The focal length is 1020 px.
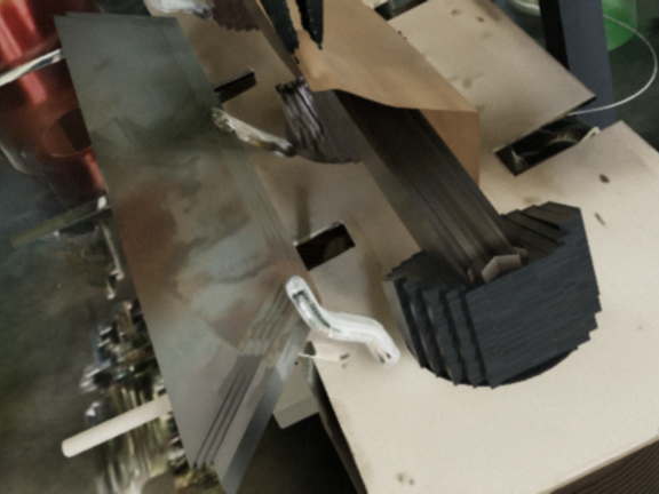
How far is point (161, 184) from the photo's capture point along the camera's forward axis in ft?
1.903

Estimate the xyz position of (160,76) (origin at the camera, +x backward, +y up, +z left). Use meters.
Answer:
(-0.664, 0.112, 0.110)

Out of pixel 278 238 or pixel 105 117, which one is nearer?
pixel 278 238

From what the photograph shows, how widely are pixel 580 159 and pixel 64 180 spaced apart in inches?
37.08

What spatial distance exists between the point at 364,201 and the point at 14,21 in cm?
92.4

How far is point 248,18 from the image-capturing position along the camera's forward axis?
0.750 m

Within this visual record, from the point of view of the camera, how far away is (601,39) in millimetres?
967

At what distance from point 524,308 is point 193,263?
176 millimetres

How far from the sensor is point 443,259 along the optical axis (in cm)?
47.8

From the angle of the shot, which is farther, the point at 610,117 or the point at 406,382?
the point at 610,117

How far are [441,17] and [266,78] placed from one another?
0.126 metres

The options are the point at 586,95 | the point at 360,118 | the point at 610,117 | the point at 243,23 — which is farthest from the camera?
the point at 610,117

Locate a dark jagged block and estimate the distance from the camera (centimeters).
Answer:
(495, 317), 43.8 centimeters

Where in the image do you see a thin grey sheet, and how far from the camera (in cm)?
[152,120], 63.0 cm

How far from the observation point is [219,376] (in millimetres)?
464

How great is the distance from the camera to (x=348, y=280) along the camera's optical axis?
1.781ft

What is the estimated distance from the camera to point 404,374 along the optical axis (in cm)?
48.8

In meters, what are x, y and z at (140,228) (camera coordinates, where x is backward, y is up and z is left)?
(-0.558, 0.010, 0.104)

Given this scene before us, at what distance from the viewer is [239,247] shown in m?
0.522
